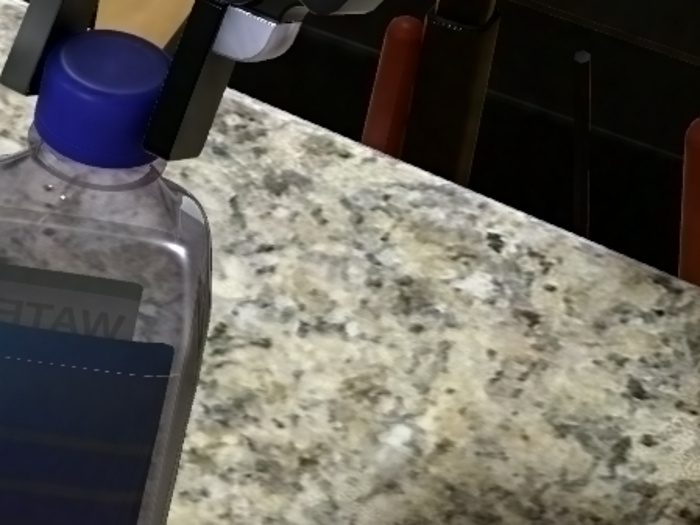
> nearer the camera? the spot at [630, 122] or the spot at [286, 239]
That's the spot at [286, 239].
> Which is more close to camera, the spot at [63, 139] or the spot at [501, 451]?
That would be the spot at [63, 139].
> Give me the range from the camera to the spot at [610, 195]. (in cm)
279 cm, roughly.
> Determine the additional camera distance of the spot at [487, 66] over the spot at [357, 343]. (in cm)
The gap is 27 cm.
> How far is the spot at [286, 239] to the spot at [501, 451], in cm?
11 cm or so.
